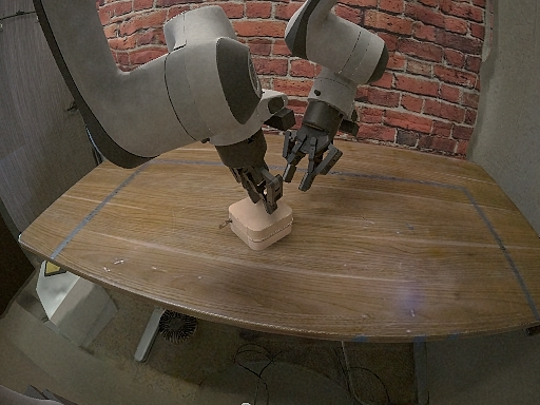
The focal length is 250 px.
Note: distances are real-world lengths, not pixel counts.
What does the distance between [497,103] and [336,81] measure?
811mm

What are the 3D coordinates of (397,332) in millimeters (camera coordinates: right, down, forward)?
(190, 195, 311)

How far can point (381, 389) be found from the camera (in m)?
0.865

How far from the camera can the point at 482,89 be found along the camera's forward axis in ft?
2.413

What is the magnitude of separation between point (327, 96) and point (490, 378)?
1.018 meters

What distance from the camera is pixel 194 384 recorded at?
914 mm

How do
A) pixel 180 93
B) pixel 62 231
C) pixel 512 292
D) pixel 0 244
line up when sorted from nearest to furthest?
pixel 180 93
pixel 512 292
pixel 62 231
pixel 0 244

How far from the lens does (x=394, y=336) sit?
0.309m

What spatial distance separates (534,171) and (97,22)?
1041mm

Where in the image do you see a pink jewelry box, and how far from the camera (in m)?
(252,232), 0.435 m

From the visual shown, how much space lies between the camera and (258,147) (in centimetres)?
35.4

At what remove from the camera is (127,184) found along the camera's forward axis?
0.658 m

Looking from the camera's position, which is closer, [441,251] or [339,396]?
[441,251]

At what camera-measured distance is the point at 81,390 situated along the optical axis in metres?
0.761

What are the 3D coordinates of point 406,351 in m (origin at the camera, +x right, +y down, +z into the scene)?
(0.698, 0.763, 1.006)

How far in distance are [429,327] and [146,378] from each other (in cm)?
121.6

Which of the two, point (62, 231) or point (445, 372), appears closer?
point (62, 231)

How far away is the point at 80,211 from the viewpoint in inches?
21.67
